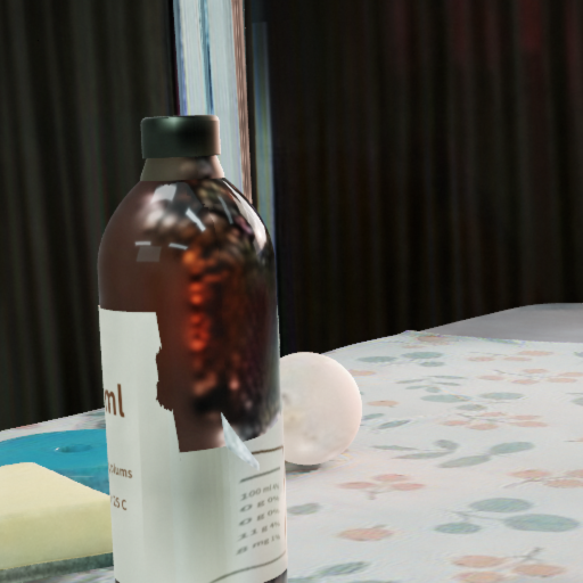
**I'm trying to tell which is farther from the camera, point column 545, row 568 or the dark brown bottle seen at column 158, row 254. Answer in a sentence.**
Given point column 545, row 568 and the dark brown bottle seen at column 158, row 254, the farther one from the lens is point column 545, row 568.

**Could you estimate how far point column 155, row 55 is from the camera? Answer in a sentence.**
Point column 155, row 55 has a depth from the camera of 127.8cm.

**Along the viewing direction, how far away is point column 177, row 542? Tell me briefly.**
Point column 177, row 542 lies at roughly 56.5cm from the camera.

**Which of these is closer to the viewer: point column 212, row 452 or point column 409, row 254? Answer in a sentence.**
For point column 212, row 452 versus point column 409, row 254, closer to the camera is point column 212, row 452.

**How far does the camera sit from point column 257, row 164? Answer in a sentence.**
Along the camera's viewing axis, point column 257, row 164 is 173.2cm out.

